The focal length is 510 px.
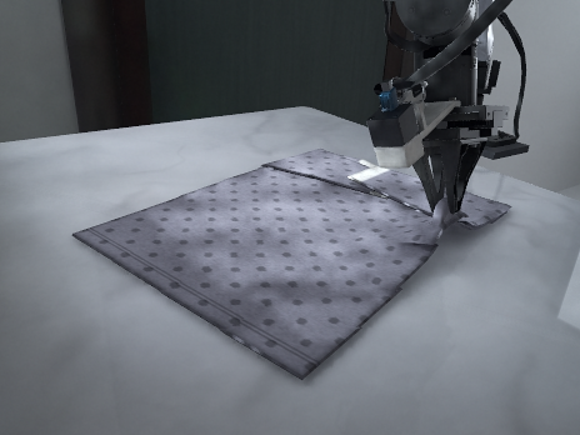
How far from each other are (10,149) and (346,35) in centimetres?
108.1

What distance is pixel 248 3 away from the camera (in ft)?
4.305

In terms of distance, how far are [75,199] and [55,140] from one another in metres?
0.249

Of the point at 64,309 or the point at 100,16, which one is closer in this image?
the point at 64,309

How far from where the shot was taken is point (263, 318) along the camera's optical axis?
1.287 feet

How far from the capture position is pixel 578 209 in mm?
634

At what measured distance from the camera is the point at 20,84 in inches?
41.99

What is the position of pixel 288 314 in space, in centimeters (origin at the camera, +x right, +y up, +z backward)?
(-0.1, -7.6, -39.8)

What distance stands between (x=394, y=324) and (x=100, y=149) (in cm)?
54.5

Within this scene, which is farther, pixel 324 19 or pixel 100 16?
pixel 324 19

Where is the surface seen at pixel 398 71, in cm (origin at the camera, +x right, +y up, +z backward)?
(36.3, 48.9, -171.0)

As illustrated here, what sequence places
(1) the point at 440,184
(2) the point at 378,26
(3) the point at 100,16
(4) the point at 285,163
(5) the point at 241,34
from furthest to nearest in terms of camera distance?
(2) the point at 378,26 → (5) the point at 241,34 → (3) the point at 100,16 → (4) the point at 285,163 → (1) the point at 440,184

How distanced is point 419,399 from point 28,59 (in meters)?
1.061

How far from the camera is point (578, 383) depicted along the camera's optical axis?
0.350 m

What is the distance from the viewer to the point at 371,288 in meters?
0.437

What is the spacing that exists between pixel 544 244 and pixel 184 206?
1.292 ft

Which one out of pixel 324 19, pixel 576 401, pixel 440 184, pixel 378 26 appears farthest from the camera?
pixel 378 26

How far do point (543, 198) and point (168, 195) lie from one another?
0.480 meters

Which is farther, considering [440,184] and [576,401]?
[440,184]

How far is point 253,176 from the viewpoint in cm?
67.0

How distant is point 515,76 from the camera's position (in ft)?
7.031

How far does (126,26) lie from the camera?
1.156m

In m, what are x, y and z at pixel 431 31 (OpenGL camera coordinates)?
(0.108, 0.142, -0.389)
